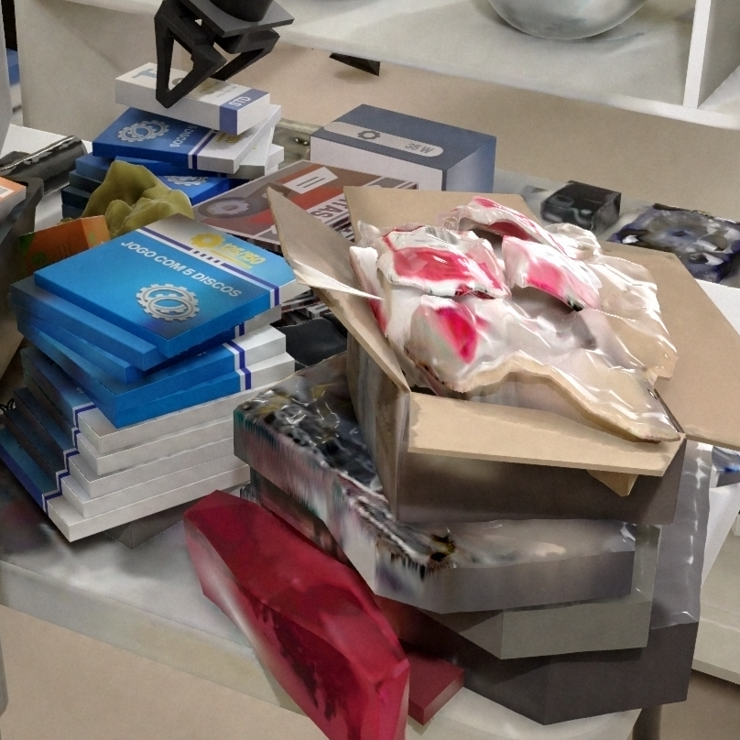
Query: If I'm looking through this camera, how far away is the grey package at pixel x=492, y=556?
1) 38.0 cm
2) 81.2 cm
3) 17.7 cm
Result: 2)
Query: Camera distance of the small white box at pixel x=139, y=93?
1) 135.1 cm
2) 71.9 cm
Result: 1)
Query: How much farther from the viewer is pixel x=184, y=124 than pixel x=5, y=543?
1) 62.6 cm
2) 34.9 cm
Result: 2)
